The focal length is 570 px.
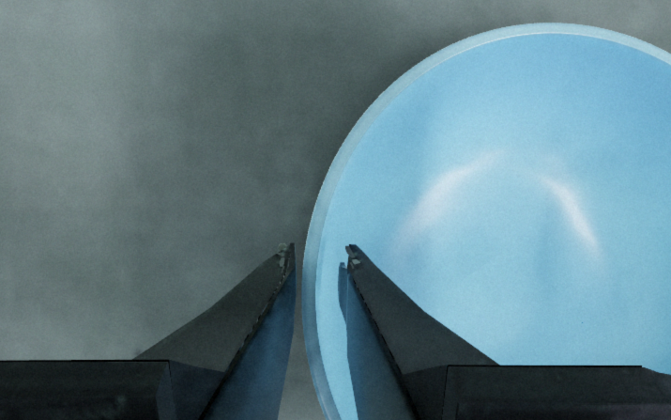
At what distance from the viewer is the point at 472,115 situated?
17.1 centimetres

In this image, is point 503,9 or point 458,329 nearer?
point 458,329

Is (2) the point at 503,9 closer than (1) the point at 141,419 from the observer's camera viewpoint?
No

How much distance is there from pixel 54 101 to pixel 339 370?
11.7cm

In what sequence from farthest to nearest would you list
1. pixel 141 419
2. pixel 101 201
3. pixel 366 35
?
1. pixel 366 35
2. pixel 101 201
3. pixel 141 419

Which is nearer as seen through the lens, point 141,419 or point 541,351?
point 141,419

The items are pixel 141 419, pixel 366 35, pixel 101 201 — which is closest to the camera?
pixel 141 419

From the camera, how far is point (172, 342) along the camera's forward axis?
0.087 meters

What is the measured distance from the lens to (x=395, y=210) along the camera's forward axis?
0.178 meters

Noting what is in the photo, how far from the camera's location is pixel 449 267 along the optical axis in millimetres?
184

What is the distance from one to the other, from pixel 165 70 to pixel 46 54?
36 mm

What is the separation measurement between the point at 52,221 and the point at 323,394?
10.1cm

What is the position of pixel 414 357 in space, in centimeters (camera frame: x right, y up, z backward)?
(1.2, -2.2, -8.5)

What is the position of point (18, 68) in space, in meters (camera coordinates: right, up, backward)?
(-0.097, 0.043, -0.172)

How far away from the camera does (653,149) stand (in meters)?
0.170

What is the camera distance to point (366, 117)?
130mm

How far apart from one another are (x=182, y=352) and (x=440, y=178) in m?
0.117

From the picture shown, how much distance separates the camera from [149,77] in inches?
7.04

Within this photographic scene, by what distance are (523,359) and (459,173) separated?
63mm

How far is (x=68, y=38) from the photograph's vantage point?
0.577ft

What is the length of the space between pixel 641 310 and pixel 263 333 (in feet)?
0.458

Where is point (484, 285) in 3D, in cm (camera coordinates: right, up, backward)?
(4.8, -2.4, -18.5)

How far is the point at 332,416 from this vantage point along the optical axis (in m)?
0.119
